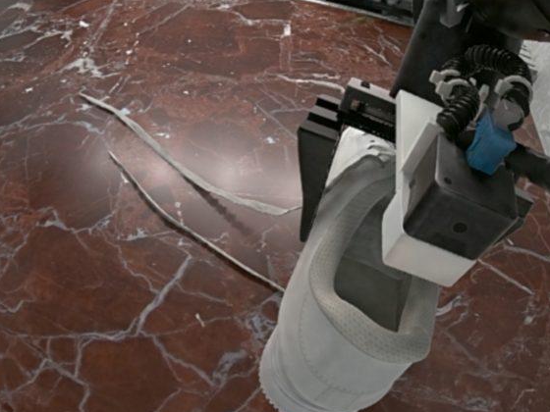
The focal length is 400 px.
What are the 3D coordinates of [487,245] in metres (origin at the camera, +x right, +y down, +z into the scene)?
(0.069, 0.012, 0.117)

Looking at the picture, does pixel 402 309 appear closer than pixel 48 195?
Yes

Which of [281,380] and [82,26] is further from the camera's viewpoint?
[82,26]

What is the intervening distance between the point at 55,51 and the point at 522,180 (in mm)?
654

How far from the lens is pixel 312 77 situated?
49.5 cm

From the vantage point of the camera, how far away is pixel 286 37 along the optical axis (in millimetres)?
544

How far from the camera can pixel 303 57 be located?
1.702 feet

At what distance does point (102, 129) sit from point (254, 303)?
0.257 meters

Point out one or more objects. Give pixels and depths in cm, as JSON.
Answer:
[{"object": "white shoelace", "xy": [172, 162], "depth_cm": 39.1}]

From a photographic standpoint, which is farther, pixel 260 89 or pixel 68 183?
pixel 260 89

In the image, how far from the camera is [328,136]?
195 mm

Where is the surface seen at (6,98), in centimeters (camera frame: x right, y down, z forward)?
(-35.3, -14.6, 43.9)

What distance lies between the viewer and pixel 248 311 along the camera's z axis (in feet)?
1.034

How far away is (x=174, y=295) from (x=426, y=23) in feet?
0.872

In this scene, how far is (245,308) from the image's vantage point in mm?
316

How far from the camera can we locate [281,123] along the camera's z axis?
0.440 meters

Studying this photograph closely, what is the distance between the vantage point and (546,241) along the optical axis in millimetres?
384

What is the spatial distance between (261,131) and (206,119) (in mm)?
63
